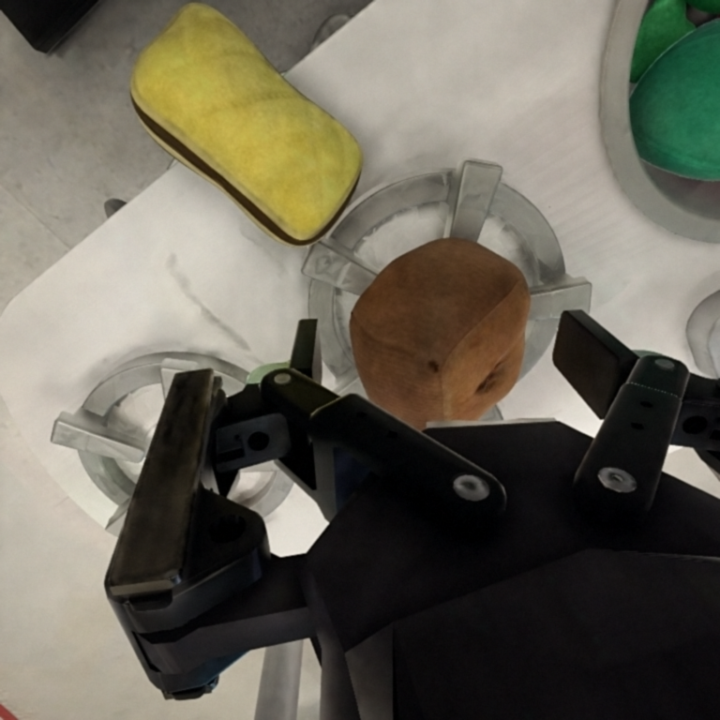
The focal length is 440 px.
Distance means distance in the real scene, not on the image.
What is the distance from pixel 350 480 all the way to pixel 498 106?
0.580ft

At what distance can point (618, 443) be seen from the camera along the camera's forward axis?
3.31 inches

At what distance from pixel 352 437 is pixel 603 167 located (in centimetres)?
19.5

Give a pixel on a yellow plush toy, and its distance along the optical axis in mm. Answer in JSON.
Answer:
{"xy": [245, 152], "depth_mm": 152}

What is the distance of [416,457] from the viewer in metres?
0.081

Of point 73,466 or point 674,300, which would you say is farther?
point 73,466

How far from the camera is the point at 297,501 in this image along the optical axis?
0.302m

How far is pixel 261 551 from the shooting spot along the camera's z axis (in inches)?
2.86

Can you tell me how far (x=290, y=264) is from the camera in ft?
0.738

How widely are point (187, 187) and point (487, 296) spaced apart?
14.7cm

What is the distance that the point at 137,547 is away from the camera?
0.067 m

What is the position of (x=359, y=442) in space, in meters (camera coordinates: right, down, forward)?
(0.000, 0.016, 0.087)

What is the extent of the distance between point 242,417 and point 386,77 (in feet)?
0.526

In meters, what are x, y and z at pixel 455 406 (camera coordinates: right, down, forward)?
(0.036, 0.017, 0.166)

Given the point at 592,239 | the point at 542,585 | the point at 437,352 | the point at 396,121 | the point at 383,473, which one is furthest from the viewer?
the point at 592,239

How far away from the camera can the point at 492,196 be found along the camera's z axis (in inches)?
7.33

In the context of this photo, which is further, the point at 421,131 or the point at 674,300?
the point at 674,300

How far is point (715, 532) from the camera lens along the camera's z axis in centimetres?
7.4
